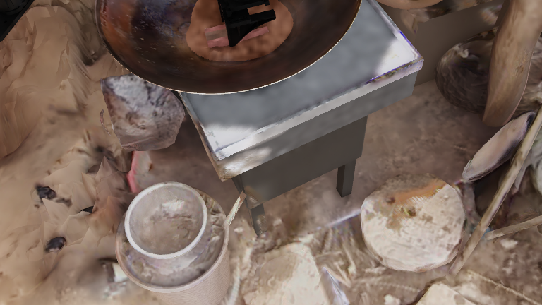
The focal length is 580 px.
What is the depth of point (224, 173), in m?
1.13
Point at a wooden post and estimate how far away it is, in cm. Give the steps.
Pixel: (513, 78)
Opposite edges: (490, 55), (529, 67)
Apparent size = sqrt((529 - 490)^2 + (67 - 55)^2) = 41 px
True size: about 10.9 cm
Distance from the camera = focal length * true size / apparent size = 580 * 10.9 / 41 = 154.2 cm
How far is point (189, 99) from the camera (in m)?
1.12
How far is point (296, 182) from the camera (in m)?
1.54
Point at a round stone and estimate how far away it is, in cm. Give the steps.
Pixel: (401, 236)
Opposite edges: (361, 226), (467, 219)
Apparent size = sqrt((467 - 361)^2 + (226 - 219)^2) = 106 px
True size: about 30.9 cm
Distance from the camera = focal length * true size / apparent size = 580 * 30.9 / 106 = 169.1 cm
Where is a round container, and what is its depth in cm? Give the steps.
Pixel: (168, 208)
Opposite edges: (125, 220), (207, 220)
Apparent size = 207 - 125 = 82 px
True size: about 19.4 cm
Distance from the camera = focal length * true size / apparent size = 580 * 19.4 / 82 = 137.2 cm
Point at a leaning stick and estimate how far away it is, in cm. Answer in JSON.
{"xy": [480, 229], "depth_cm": 161.8}
